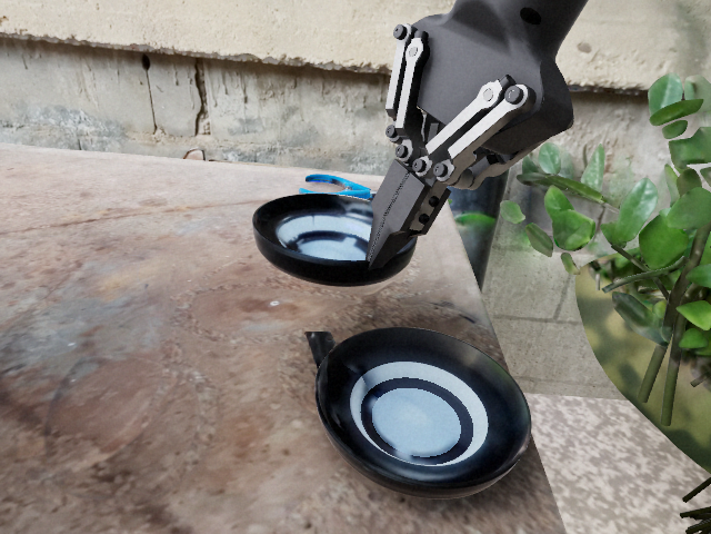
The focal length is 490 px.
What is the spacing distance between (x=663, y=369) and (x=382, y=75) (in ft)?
2.523

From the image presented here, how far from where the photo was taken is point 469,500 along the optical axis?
0.220 m

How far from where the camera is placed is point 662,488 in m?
1.181

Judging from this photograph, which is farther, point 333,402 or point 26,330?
point 26,330

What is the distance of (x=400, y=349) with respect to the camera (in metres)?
0.289

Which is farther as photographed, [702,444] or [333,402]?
[702,444]

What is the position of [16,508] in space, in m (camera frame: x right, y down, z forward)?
(-0.137, 0.097, 0.199)

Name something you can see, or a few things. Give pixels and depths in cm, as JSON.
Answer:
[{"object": "round black dish", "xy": [332, 249], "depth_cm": 31.6}]

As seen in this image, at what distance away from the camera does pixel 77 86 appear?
41.39 inches

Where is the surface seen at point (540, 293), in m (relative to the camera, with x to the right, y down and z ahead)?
(0.474, 0.067, 1.263)

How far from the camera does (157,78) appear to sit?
1.036 metres

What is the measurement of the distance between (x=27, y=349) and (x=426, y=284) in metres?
0.263

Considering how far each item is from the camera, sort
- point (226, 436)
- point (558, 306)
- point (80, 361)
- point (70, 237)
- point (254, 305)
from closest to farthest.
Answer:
point (226, 436) < point (80, 361) < point (254, 305) < point (70, 237) < point (558, 306)

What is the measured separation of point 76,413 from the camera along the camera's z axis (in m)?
0.242

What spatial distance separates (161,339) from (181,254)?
105 millimetres

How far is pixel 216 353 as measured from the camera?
11.29 inches

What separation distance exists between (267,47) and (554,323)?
3.184ft

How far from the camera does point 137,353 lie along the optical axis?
0.924 feet
